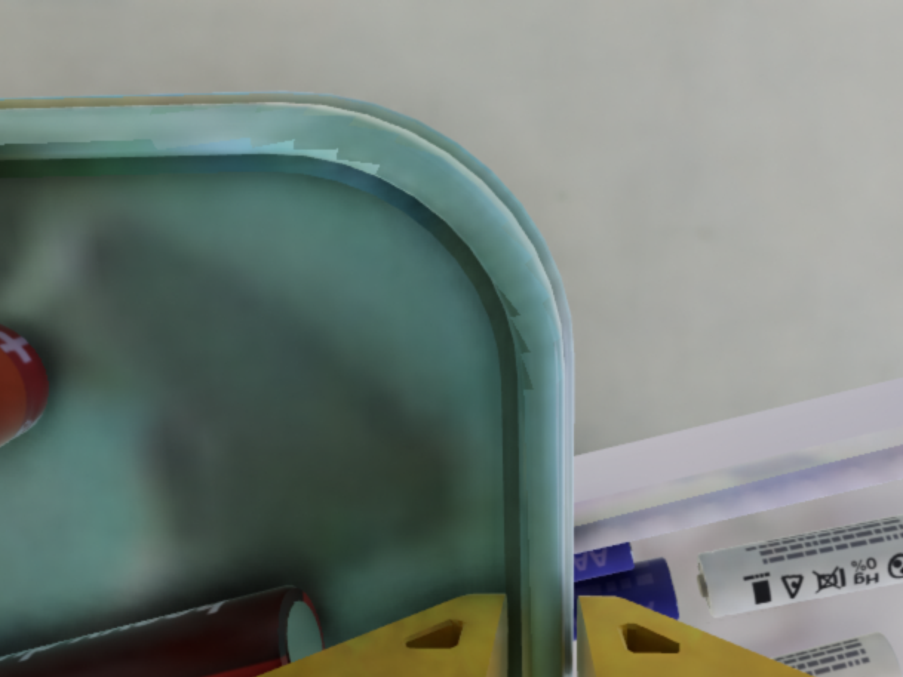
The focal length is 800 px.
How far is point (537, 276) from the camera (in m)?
0.078
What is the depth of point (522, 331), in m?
0.079
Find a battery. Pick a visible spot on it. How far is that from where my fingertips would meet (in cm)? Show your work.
Where the fingertips would meet: pixel (538, 627), depth ≈ 9.4 cm
Battery: pixel (782, 578), depth ≈ 16.4 cm
Ahead = object depth - fingertip depth = 16.4 - 9.4 = 7.0 cm
Right of the fingertips ≈ 5.1 cm
Down from the fingertips ≈ 1.4 cm
Distance = √(ahead² + right² + down²) = √(7.0² + 5.1² + 1.4²) = 8.8 cm
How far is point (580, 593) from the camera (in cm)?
16.8
